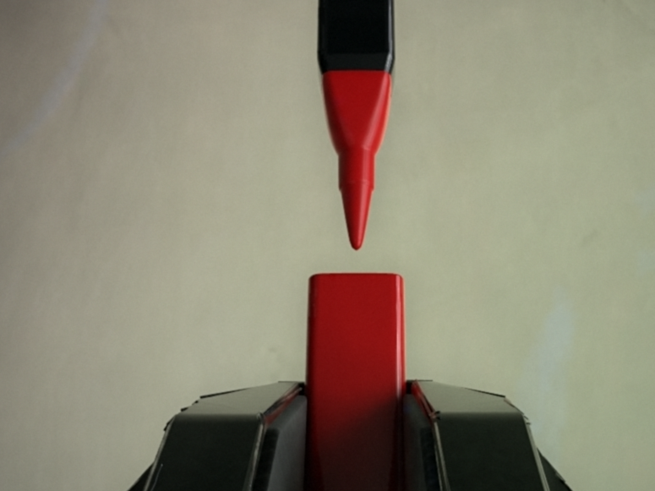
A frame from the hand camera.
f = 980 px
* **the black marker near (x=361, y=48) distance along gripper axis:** 1.1 in.
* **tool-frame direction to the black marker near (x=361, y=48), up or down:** Up.
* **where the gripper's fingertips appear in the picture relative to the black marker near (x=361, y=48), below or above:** Below.
